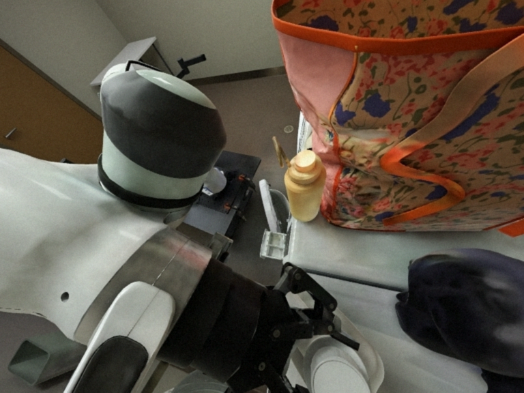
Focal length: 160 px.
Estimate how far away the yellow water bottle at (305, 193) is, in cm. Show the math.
Physical span: about 8.2 cm
Endpoints: (288, 197), (323, 191)
Span in pixels = sqrt((323 - 288)^2 + (197 - 191)^2) = 36 px
Depth = focal length * physical span / span in pixels = 160 * 8.2 / 36 = 36.4 cm
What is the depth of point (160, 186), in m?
0.147
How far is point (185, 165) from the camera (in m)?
0.139
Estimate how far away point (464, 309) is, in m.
0.254
